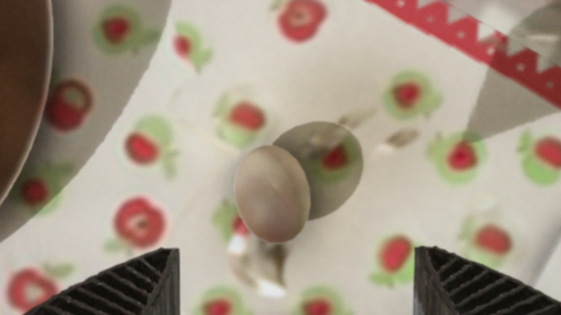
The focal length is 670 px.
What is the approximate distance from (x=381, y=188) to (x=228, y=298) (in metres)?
0.062

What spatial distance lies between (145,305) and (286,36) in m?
0.126

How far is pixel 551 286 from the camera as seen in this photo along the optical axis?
8.43 inches

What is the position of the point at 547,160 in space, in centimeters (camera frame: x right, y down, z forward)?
(8.8, 0.1, 22.3)

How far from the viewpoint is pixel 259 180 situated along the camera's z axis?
0.204 metres

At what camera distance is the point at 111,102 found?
22.5 centimetres

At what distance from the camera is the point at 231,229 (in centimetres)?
22.2

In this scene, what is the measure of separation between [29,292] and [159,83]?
8.1 cm

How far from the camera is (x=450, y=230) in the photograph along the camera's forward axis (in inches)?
8.72

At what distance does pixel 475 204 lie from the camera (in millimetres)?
222

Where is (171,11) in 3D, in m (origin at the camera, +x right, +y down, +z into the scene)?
(-0.037, -0.049, 0.226)

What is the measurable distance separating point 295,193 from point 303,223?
1.0cm

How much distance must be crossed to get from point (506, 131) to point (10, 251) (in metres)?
0.169

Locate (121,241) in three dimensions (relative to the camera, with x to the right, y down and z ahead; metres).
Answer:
(-0.052, 0.028, 0.222)

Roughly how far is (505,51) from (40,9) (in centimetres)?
15.0

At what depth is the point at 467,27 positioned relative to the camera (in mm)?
226

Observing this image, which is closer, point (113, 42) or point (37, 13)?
point (37, 13)

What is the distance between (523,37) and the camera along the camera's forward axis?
22.6 centimetres

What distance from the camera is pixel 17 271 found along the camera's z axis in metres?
0.222
